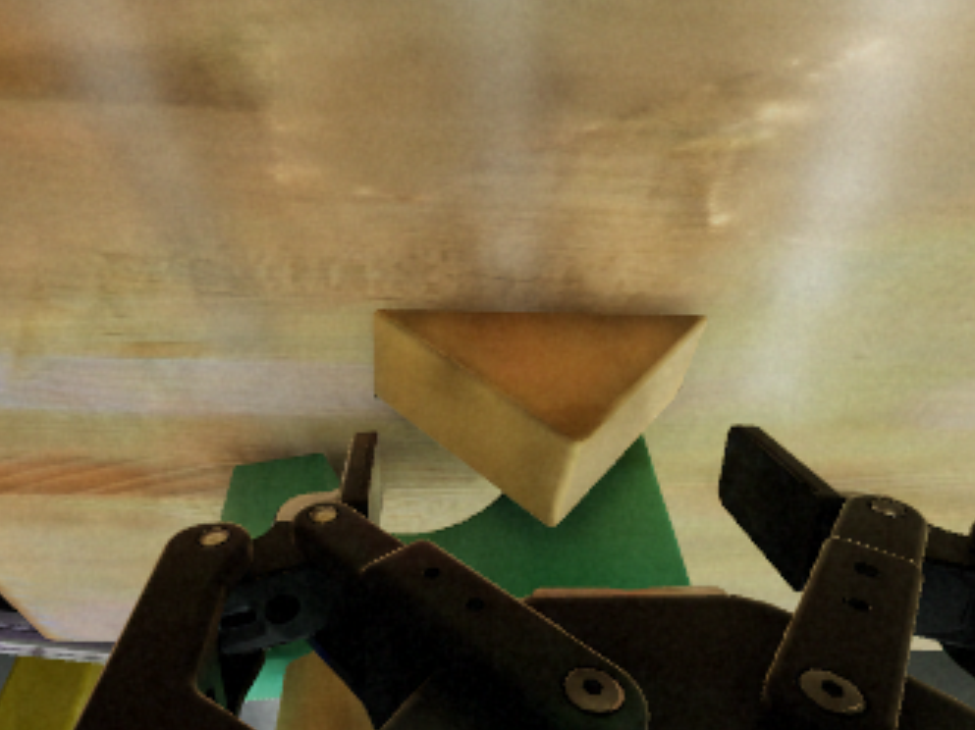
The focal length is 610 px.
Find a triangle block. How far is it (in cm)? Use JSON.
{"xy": [543, 422], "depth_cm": 15.1}
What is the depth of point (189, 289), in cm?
17.7
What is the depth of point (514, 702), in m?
0.07
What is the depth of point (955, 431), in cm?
22.3
